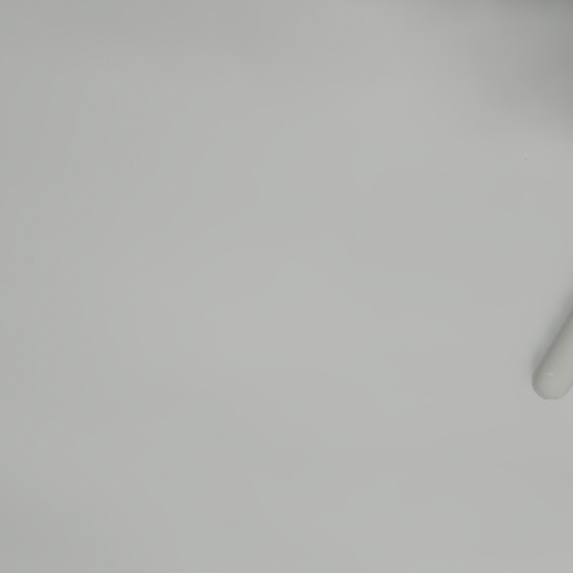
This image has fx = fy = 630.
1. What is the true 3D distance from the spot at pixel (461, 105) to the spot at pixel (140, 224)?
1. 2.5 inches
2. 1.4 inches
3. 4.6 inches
3
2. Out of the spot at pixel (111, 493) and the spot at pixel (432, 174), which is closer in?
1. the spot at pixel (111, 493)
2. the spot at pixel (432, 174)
2
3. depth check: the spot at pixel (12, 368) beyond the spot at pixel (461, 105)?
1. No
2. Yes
2
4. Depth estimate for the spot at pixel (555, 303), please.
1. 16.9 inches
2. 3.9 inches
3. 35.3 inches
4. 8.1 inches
4
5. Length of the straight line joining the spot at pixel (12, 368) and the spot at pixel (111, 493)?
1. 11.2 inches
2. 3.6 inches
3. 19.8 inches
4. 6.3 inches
2
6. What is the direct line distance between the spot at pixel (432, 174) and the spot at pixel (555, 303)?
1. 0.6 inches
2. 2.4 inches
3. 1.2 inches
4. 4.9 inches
2
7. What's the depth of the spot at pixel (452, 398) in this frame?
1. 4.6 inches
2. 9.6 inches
2
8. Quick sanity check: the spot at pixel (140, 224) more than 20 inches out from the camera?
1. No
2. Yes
1
